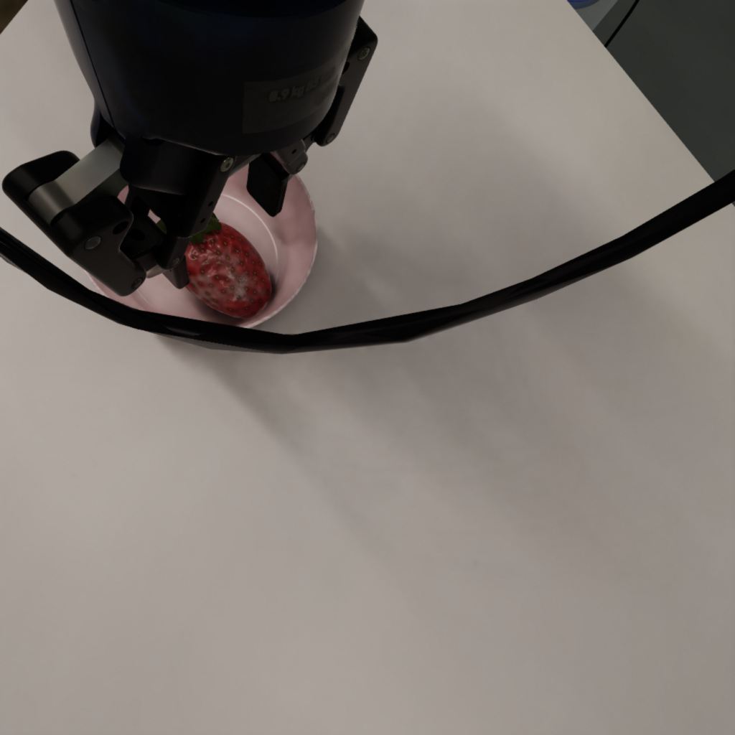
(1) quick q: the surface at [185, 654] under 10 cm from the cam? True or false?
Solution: false
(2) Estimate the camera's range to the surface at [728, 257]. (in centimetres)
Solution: 40.9 cm
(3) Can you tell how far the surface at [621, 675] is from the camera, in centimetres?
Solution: 31.0 cm
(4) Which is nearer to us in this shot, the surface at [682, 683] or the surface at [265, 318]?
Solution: the surface at [265, 318]
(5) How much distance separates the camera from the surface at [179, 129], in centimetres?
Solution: 12.5 cm
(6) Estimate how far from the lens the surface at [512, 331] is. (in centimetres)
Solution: 33.8 cm
